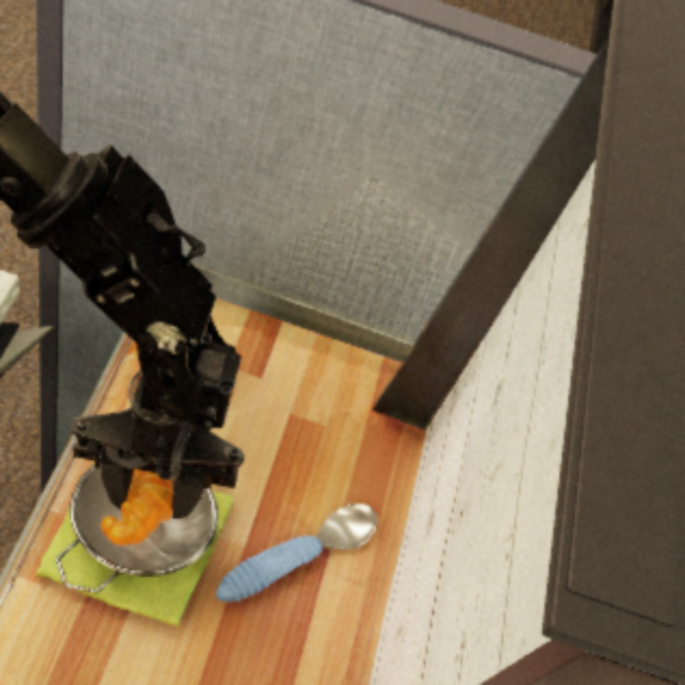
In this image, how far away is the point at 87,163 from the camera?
37.4 centimetres

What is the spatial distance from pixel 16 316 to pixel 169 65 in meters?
0.785

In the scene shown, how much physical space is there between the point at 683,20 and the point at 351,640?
0.394 meters

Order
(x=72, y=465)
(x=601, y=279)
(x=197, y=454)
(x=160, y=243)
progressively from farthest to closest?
(x=72, y=465) > (x=197, y=454) > (x=160, y=243) > (x=601, y=279)

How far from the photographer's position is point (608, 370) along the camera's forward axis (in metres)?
0.276

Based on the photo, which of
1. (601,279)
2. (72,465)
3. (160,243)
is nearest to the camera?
(601,279)

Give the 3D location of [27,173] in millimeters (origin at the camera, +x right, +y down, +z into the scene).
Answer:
(-127, -67, 355)

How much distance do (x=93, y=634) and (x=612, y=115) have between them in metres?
0.408

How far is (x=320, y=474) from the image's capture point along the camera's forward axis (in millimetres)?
648

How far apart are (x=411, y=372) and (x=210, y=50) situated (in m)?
0.263

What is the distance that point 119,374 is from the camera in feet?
2.158

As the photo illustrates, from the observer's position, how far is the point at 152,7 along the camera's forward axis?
0.609 metres

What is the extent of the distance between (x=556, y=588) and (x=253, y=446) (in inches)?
17.42

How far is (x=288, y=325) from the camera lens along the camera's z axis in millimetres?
733

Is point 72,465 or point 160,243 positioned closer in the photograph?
point 160,243

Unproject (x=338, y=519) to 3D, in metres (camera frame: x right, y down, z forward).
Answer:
(-0.003, 0.128, 0.625)

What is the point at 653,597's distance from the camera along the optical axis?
0.228 m

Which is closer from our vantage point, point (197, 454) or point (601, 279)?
point (601, 279)

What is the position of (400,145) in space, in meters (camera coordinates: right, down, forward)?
(0.039, -0.134, 0.647)

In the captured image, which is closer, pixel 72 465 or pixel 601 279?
pixel 601 279

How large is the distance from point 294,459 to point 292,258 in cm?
17.4

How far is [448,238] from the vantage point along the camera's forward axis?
69.3 centimetres

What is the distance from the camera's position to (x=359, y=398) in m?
0.703
